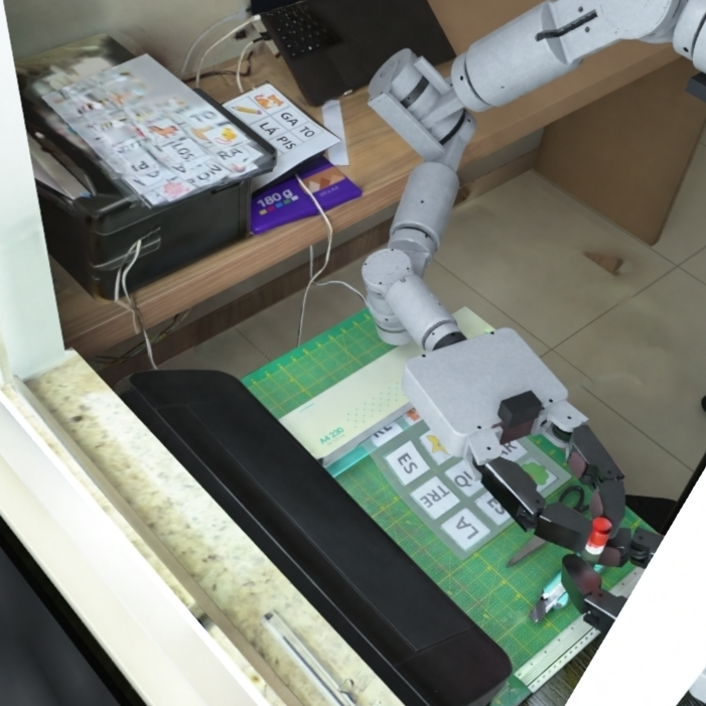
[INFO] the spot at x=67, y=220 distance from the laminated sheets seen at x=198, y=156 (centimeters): 22
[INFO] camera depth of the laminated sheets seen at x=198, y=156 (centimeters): 150
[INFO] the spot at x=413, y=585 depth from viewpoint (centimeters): 113
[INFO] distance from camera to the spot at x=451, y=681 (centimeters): 100
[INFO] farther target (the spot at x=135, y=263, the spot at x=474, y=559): spot at x=135, y=263
